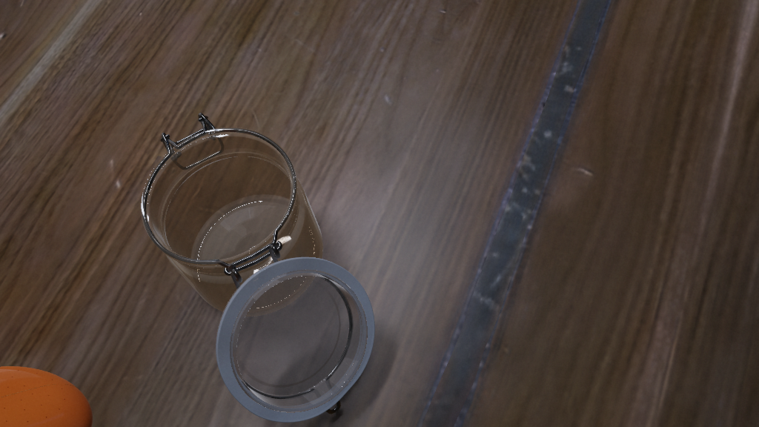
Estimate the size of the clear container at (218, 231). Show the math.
Actual size ~ 16.0 cm
Edges: (190, 134), (333, 412)
Apparent size = sqrt((333 - 190)**2 + (412 - 134)**2) = 313 px
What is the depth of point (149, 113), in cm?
48.1
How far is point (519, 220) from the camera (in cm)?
41.4
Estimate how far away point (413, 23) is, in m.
0.495
